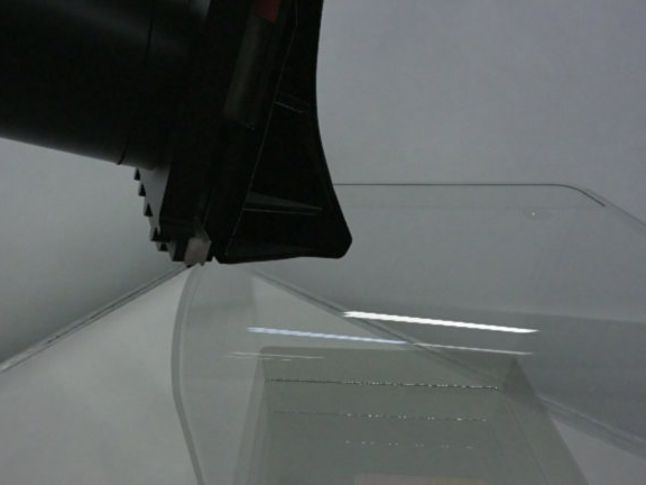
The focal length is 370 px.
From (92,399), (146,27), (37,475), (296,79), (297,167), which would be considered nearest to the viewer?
(146,27)

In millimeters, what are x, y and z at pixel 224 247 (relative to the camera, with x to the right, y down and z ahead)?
(-36, 2, 133)

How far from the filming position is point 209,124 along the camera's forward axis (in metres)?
0.102

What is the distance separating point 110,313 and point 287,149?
62.1cm

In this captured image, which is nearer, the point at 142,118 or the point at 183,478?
the point at 142,118

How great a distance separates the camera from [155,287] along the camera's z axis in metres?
0.696

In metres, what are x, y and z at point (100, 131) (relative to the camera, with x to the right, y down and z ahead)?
(-0.063, -0.031, 0.101)

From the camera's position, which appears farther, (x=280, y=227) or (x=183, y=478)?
(x=183, y=478)

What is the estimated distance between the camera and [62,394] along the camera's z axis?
0.485 meters

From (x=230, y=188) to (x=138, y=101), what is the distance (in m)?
0.038

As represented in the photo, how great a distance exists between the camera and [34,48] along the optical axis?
8.3cm

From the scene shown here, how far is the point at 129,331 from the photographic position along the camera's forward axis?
59.2 centimetres

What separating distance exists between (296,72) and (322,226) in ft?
0.232

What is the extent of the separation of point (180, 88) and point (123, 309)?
64.4 centimetres

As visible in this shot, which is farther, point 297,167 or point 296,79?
point 297,167

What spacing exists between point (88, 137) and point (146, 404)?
1.567ft

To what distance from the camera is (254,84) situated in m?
0.109

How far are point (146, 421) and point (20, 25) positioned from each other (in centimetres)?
49.1

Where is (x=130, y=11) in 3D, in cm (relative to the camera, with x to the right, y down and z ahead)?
(-5.0, -6.0, 9.4)

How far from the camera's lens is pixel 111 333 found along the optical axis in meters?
0.587

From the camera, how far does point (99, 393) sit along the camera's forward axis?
48.9 cm

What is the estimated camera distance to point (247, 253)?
0.479 feet

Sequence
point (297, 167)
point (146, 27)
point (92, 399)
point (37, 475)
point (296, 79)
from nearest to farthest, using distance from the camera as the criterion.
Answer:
point (146, 27), point (296, 79), point (297, 167), point (37, 475), point (92, 399)
